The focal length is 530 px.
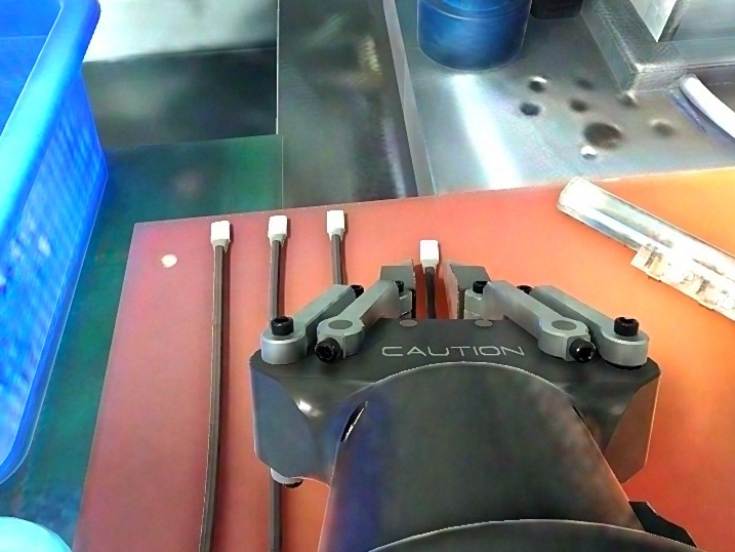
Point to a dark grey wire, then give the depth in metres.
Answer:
(210, 488), 0.188 metres

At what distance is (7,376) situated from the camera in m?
0.295

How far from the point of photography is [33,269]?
0.317m

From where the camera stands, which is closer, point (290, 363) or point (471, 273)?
point (290, 363)

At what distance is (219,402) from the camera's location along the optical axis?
0.672 ft

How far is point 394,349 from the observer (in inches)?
4.94

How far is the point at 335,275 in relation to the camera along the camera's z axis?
9.10 inches

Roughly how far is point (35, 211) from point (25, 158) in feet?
0.196

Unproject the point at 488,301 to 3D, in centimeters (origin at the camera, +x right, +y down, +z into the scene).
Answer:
(3.6, 0.7, 15.3)

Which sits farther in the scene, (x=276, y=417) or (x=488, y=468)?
(x=276, y=417)

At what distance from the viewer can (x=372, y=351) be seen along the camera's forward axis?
12.5 cm

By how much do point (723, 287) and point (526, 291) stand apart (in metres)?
0.117

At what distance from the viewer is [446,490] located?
0.205 feet

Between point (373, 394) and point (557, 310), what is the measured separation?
6.6 cm

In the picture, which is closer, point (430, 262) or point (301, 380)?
point (301, 380)

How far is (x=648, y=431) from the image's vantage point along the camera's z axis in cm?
11.6

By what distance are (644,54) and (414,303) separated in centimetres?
23.1

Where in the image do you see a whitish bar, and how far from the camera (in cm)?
[681,259], 21.9 cm

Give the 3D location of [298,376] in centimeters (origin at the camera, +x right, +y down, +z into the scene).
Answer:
(-1.4, 2.1, 11.4)
